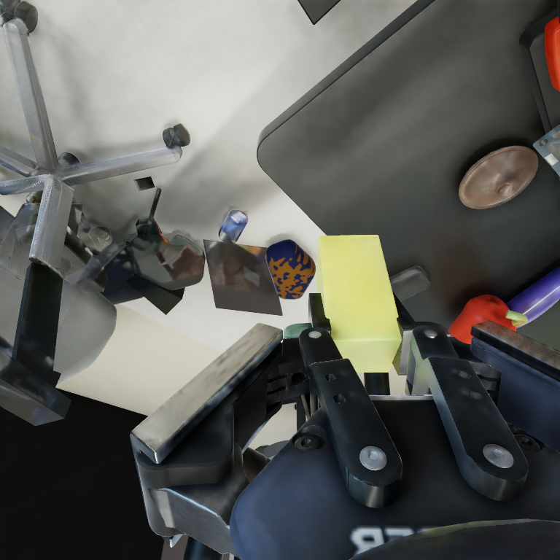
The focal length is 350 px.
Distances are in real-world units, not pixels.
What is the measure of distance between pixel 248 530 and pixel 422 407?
54 mm

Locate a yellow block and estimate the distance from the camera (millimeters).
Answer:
[349,272], 159 millimeters

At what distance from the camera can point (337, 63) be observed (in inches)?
32.87

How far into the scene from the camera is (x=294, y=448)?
0.08 meters

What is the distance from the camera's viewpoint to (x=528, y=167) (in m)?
0.23

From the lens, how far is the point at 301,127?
22.3cm

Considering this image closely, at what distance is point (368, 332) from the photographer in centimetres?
13.8

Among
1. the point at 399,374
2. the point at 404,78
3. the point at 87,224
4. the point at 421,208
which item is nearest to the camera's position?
the point at 399,374

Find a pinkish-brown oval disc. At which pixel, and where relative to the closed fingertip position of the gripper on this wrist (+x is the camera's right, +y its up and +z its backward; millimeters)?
(480, 184), offset (100, 78, -66)

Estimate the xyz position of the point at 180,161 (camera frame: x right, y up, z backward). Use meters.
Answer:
(-0.292, 0.348, -1.036)

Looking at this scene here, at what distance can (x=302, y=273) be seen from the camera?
1240mm

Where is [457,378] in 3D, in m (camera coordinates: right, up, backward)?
(0.048, -0.027, -0.096)

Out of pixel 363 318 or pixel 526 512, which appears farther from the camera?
pixel 363 318

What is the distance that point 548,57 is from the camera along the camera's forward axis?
0.18 metres

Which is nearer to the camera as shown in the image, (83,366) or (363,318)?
(363,318)

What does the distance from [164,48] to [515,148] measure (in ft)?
2.80

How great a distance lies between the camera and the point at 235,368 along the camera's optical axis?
0.10m

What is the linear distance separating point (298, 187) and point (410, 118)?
84mm

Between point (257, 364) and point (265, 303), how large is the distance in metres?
1.44
